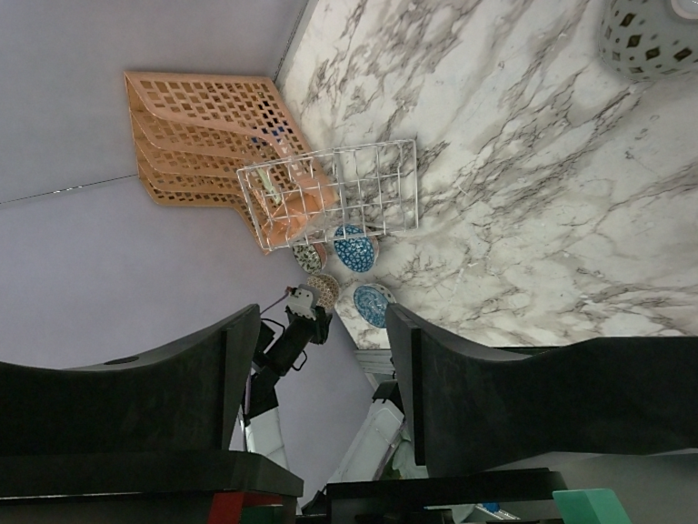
Could you estimate how far the orange plastic file organizer near column 163, row 103 is from the camera (millimetres)? Return JSON.
Answer: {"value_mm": 420}
the depth at the white wire dish rack near column 337, row 162 (millimetres)? Return JSON.
Answer: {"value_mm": 540}
The surface at column 44, row 285 closer than the surface at column 530, row 25? Return JSON.
Answer: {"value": false}
Next: depth of the surface at column 352, row 108 minus depth of the surface at column 486, row 473. [millimetres] Return JSON.
Answer: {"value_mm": 409}
If I'm looking through this camera, how far away is the surface at column 548, row 150 (millimetres)? Return JSON.
Answer: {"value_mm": 319}
